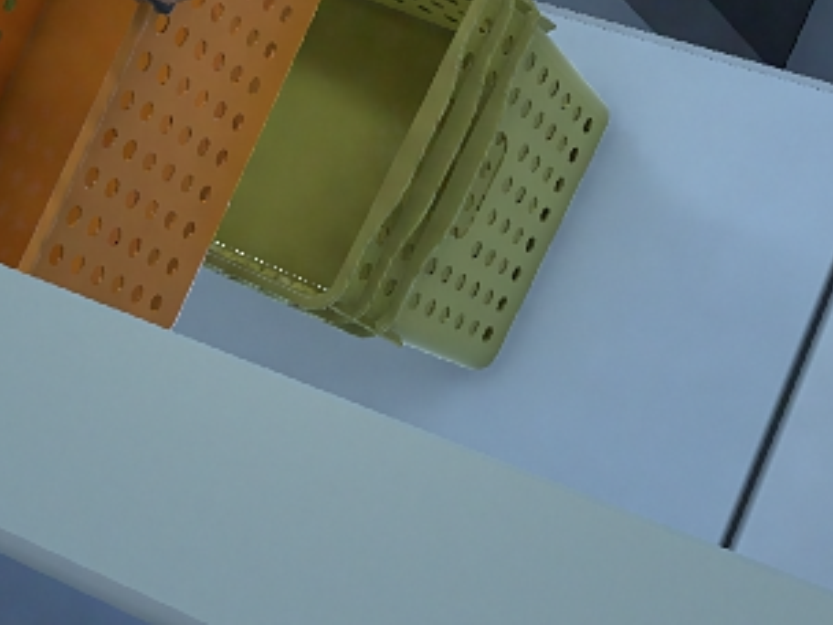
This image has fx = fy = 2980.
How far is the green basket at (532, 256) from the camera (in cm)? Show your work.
Physical size ≈ 14.6 cm
Edges: (407, 345), (570, 63)
Size in the image = √((570 - 407)² + (345 - 63)²) = 326 px
Distance = focal length × physical size / size in the image = 2980 × 14.6 / 326 = 133.5 cm
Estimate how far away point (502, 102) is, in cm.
127.5
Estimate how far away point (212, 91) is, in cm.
118.1
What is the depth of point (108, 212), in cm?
114.7
